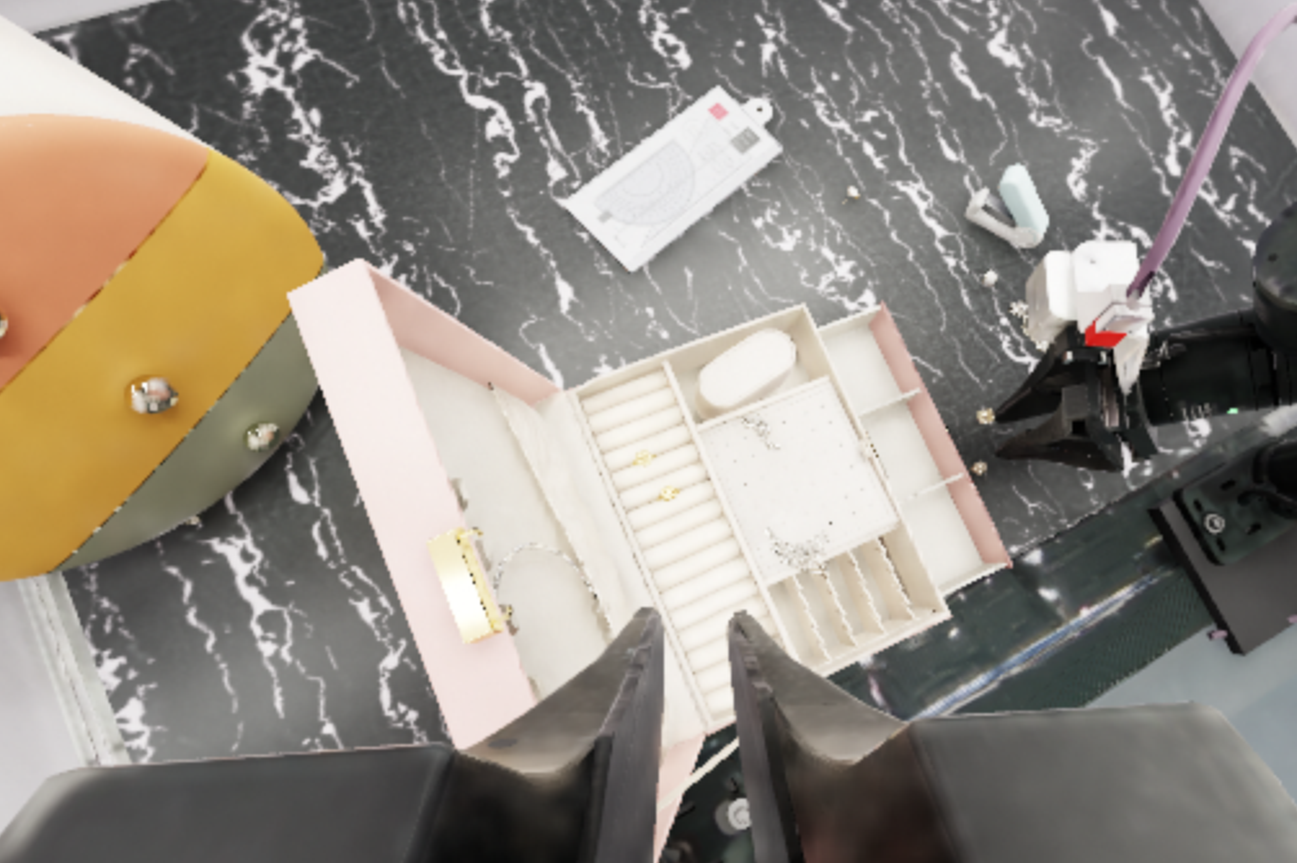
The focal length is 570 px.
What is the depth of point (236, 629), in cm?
38.3
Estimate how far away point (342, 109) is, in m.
0.456
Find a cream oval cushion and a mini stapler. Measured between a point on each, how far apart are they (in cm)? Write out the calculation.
Cream oval cushion: at (719, 396), depth ≈ 36.3 cm
Mini stapler: at (1029, 218), depth ≈ 47.7 cm
Difference in the image plane ≈ 30.9 cm
Depth difference = 47.7 - 36.3 = 11.4 cm
Total distance = √(difference in the image plane² + depth difference²) = √(30.9² + 11.4²) = 32.9 cm
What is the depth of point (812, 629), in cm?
35.6
